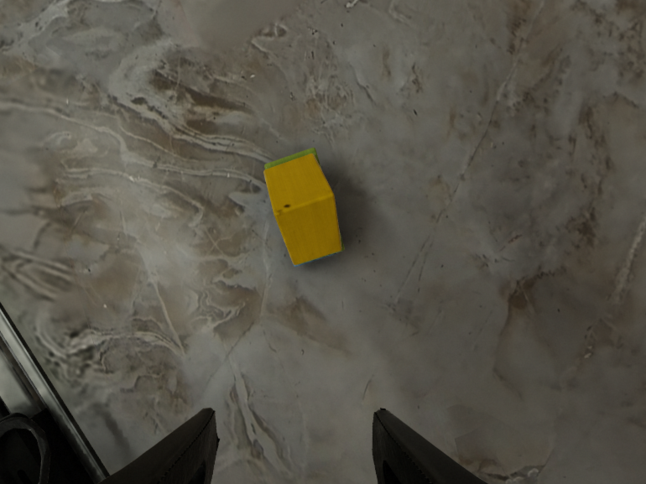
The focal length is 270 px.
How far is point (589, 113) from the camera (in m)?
0.166
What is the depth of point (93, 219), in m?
0.185
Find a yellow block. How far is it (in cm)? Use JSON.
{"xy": [303, 199], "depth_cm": 12.3}
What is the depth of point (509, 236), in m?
0.178
